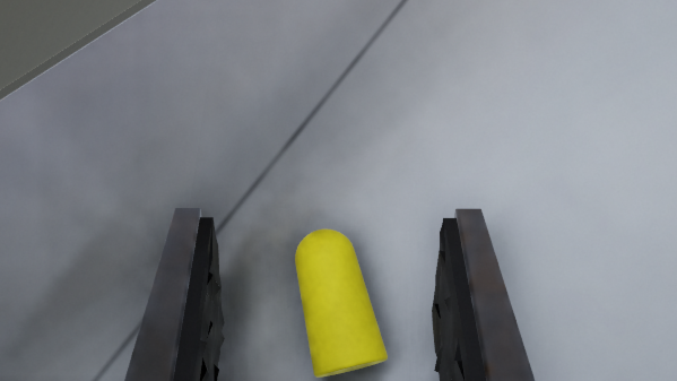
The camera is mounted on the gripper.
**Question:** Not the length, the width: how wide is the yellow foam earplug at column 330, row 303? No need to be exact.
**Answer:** 1 centimetre

